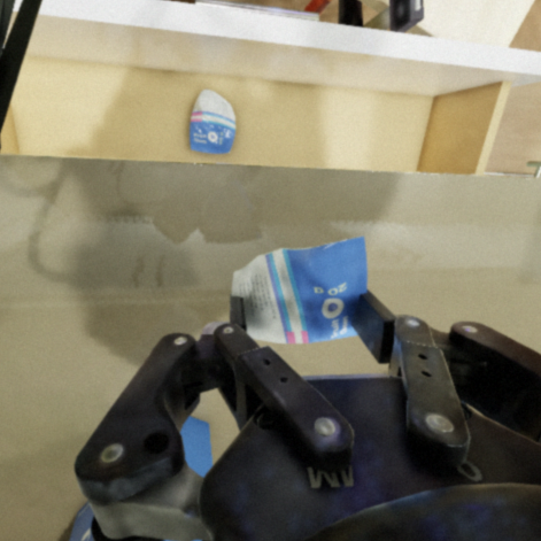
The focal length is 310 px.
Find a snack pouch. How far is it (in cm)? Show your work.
Pixel: (214, 111)
Edges: (190, 121), (235, 121)
Span in pixels = 235 − 190 = 45 px
Actual span ≈ 5.5 cm
Depth = focal length × actual span / span in pixels = 310 × 5.5 / 45 = 37.9 cm
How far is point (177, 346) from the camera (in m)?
0.11
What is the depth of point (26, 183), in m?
0.22
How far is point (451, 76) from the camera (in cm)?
32.5
